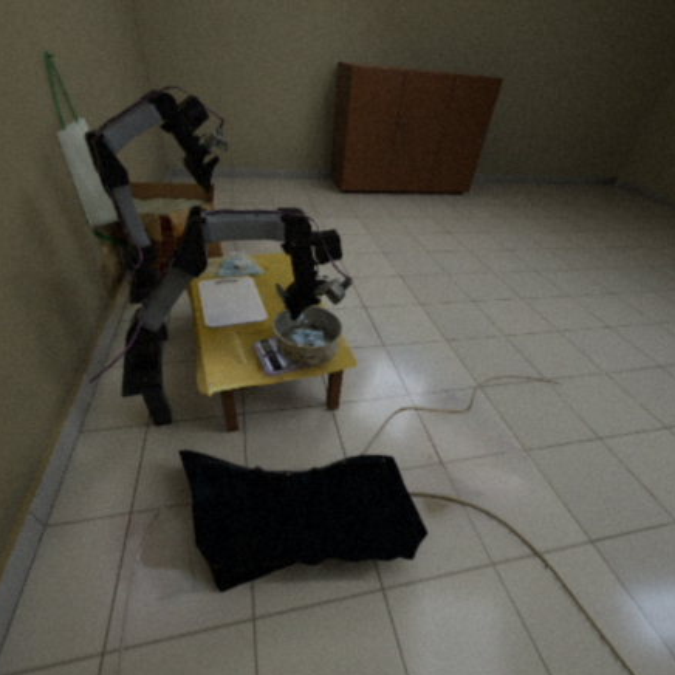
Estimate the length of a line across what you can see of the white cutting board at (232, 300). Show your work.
Real size ~ 20.4 cm
Edges: (201, 305), (259, 297)
Size in the image = sqrt((259 - 201)**2 + (305 - 297)**2) = 59 px
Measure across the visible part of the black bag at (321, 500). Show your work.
Real size ~ 52.9 cm
Edges: (193, 523), (405, 486)
Size in the image = sqrt((405 - 193)**2 + (523 - 486)**2) = 215 px
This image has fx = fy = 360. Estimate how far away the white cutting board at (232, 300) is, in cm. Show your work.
Depth = focal length * real size / size in the image = 360 * 20.4 / 59 = 124.5 cm
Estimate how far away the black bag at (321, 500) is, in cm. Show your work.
Depth = focal length * real size / size in the image = 360 * 52.9 / 215 = 88.6 cm
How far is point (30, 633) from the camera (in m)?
0.748
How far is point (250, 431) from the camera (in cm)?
117.2
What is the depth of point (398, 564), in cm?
90.3
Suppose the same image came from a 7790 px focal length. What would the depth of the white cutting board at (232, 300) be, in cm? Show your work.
Depth = focal length * real size / size in the image = 7790 * 20.4 / 59 = 2693.5 cm
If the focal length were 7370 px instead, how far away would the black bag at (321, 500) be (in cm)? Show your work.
Depth = focal length * real size / size in the image = 7370 * 52.9 / 215 = 1813.4 cm
